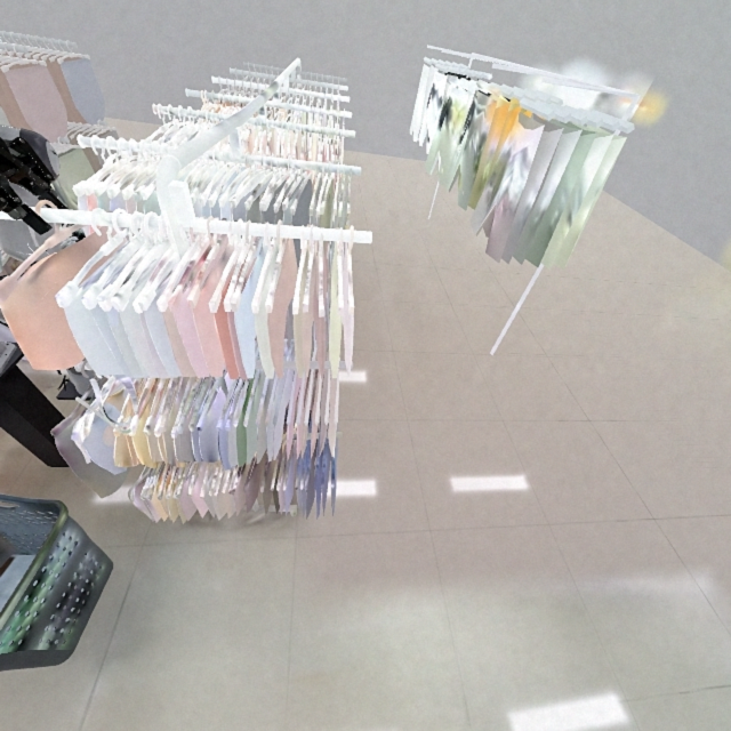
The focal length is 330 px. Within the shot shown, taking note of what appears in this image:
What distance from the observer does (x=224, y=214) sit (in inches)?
29.83

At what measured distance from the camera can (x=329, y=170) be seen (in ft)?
2.696

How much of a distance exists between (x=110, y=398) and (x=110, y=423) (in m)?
0.169

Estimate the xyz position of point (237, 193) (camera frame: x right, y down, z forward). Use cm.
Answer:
(-29.8, -39.8, 75.8)

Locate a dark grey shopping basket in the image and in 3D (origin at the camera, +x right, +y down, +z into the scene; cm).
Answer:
(77, 537), at (-86.3, 51.5, 98.0)

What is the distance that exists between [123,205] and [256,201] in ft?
0.947

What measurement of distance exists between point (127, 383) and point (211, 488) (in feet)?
1.414

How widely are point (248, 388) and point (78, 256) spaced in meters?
0.416

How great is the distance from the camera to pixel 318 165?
815 millimetres

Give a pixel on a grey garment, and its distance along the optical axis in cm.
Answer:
(109, 487), 79.8 cm

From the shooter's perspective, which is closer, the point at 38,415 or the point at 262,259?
the point at 262,259

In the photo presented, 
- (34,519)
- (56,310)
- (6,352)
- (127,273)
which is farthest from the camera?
(6,352)

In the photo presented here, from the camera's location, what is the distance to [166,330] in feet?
1.723

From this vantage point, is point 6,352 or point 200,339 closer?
point 200,339

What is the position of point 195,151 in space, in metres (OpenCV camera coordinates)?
(-0.286, -0.362, 0.552)

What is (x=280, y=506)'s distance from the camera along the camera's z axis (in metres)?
1.026

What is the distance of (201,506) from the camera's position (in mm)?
978

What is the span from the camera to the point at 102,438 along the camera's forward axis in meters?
0.724

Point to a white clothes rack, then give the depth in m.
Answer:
(176, 206), 0.495 m

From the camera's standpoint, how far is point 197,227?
522mm
